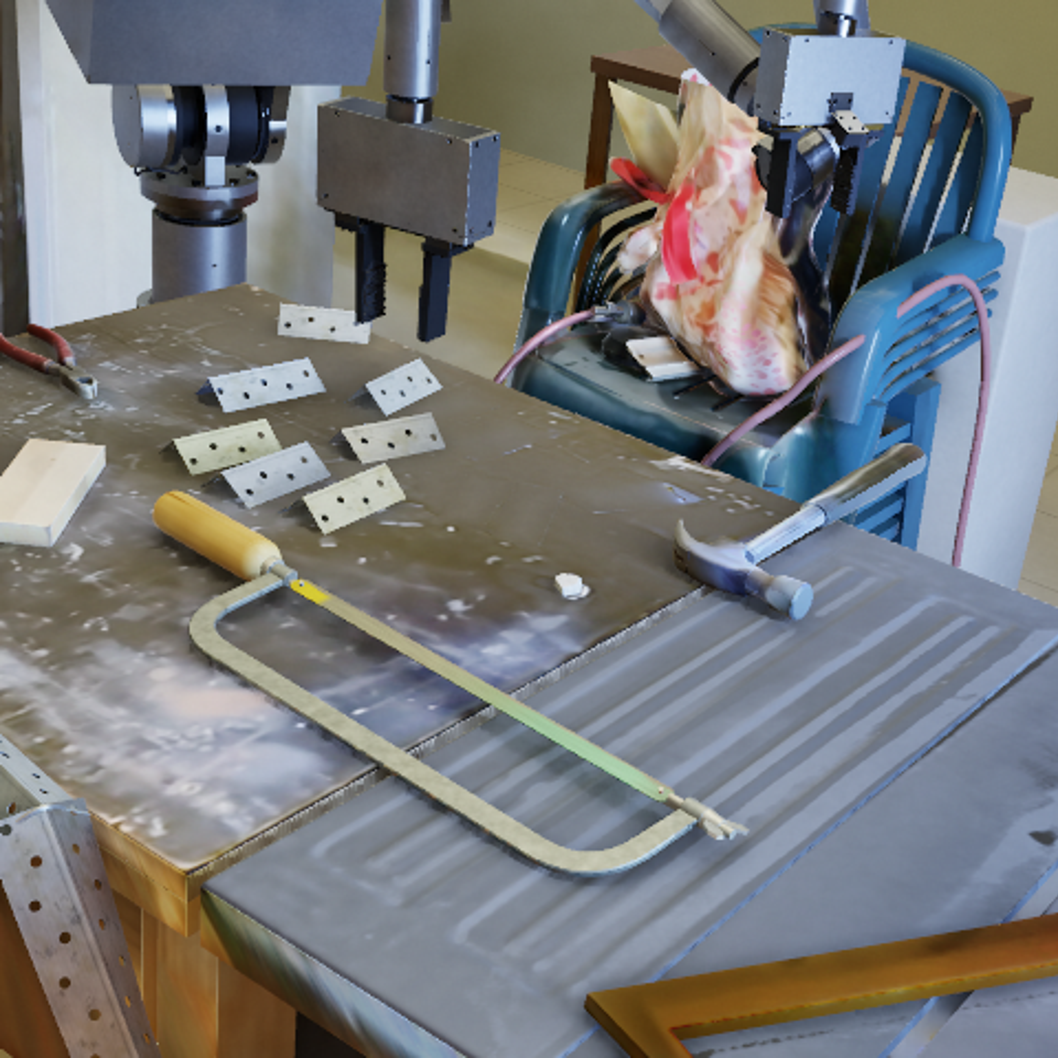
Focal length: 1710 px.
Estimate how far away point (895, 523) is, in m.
2.510
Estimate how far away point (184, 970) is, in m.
0.894
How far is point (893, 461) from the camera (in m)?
1.393
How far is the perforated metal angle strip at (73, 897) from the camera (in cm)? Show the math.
Physical span ≈ 4.8 cm
Edges: (15, 915), (110, 887)
Apparent span = √((110 − 15)² + (915 − 887)²) = 99 px
Depth = focal length × physical span ÷ apparent span = 1710 × 4.8 ÷ 99 = 82.9 cm
